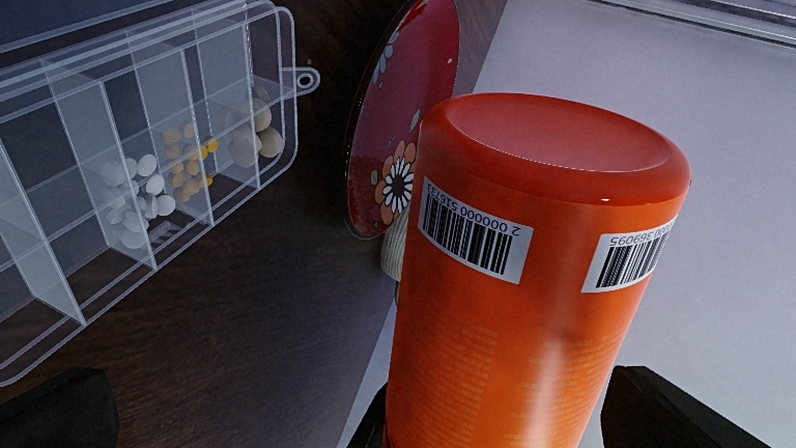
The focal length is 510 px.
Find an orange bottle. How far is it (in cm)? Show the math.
Location: (480, 325)
Endpoints: (402, 262), (643, 293)
Apparent span = √((643 - 402)² + (293 - 262)²) = 243 px
Real span ≈ 4.8 cm
Depth = focal length × real span / apparent span = 510 × 4.8 / 243 = 10.1 cm
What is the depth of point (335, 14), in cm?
23.5
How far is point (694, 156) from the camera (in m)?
0.526
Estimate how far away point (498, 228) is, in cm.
8.6
